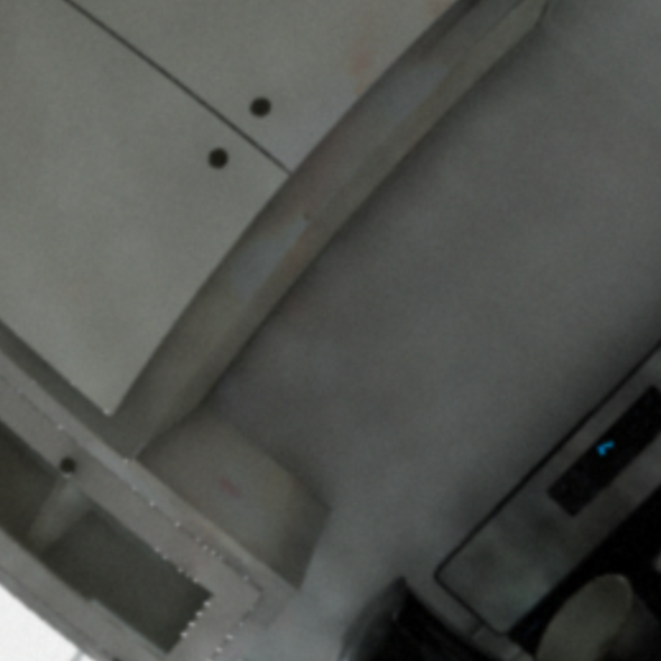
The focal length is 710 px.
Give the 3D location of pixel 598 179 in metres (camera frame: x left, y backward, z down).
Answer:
(-0.448, -1.167, -0.279)

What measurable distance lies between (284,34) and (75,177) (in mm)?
333

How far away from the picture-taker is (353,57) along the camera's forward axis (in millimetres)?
871

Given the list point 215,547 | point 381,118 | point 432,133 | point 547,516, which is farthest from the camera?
point 432,133

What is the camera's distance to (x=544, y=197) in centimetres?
118.7

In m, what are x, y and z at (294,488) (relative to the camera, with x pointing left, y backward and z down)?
(0.068, -1.288, 0.288)

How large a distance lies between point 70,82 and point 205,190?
267 millimetres

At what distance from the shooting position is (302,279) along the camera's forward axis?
1.27 m

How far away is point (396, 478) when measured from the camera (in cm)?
129.4

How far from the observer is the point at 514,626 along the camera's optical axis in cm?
112.4

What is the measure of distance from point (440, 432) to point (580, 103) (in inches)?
25.39

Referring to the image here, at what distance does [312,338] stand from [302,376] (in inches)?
2.86

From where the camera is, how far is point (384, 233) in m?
1.24

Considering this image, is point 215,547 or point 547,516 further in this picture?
point 547,516

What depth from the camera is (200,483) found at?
107.7 centimetres

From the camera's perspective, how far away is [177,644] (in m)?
1.05

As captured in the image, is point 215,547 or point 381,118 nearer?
point 381,118

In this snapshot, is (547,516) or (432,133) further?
(432,133)

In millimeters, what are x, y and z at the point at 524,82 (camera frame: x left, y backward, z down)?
(-312, -1168, -444)

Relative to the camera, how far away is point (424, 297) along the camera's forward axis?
1.24 m

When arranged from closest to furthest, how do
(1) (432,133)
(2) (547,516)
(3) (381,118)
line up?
(3) (381,118) → (2) (547,516) → (1) (432,133)

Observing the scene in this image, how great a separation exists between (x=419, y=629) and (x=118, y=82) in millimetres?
989

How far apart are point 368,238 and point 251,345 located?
0.28 meters
